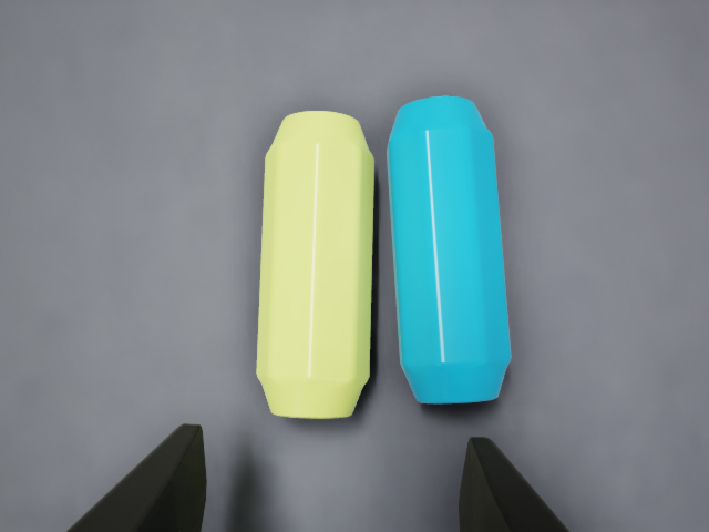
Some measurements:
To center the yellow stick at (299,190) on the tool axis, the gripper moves 1 centimeter left and 3 centimeters up.
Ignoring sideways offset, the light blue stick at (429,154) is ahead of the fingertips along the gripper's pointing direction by 3 centimeters.
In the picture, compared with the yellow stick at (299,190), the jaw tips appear lower.
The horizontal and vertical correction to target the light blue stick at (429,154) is 1 centimeter to the right and 3 centimeters up.
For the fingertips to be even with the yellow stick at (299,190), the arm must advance 3 centimeters.
